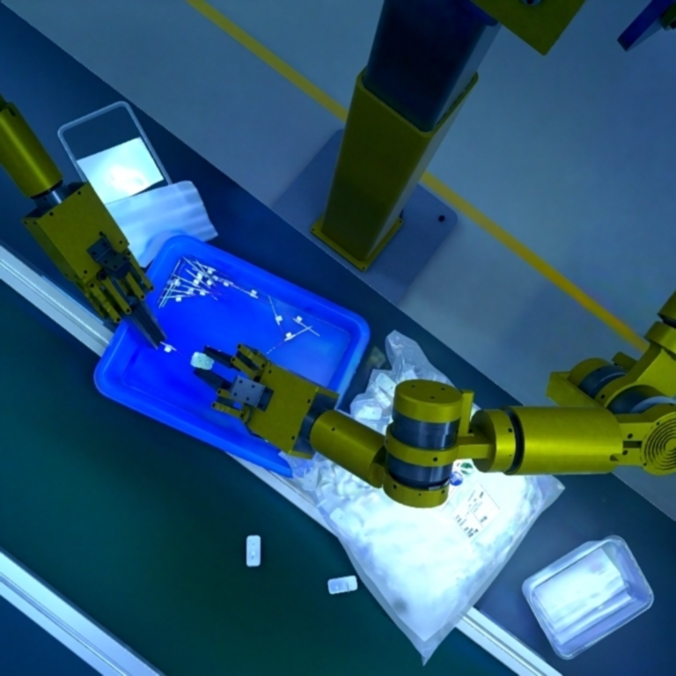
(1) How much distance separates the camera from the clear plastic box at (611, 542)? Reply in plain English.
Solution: Roughly 886 millimeters from the viewpoint.
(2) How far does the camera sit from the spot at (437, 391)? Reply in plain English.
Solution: That's 542 millimeters.
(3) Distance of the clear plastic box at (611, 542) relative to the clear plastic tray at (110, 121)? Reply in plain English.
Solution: Roughly 1007 millimeters.
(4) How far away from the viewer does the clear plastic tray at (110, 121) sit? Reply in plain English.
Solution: Close to 950 millimeters.
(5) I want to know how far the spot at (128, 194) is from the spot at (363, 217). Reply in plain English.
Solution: They're about 619 millimeters apart.
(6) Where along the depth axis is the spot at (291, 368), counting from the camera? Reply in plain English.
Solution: About 915 millimeters from the camera.
